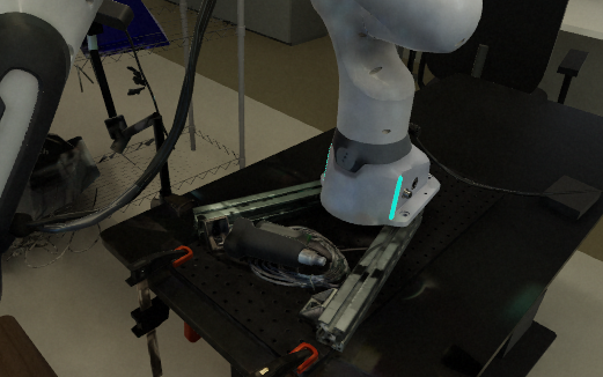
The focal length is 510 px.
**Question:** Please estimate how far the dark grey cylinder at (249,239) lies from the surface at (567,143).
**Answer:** 87.4 cm

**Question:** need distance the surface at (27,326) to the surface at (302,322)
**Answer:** 131.4 cm

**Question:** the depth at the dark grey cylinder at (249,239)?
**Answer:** 77.8 cm

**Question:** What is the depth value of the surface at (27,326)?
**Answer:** 164.7 cm

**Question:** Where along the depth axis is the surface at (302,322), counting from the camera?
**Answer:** 71.1 cm

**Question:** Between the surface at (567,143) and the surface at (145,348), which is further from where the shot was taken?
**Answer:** The surface at (145,348)

